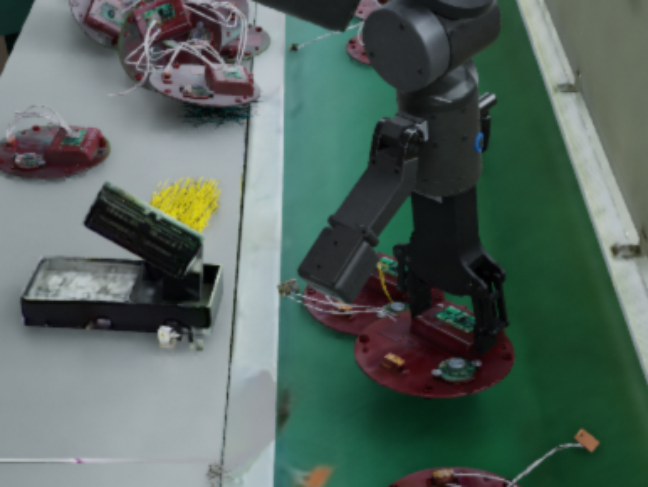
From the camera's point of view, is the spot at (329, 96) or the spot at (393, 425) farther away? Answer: the spot at (329, 96)
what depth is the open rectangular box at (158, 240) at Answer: approx. 119.1cm
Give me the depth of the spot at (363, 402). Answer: approx. 113.5cm
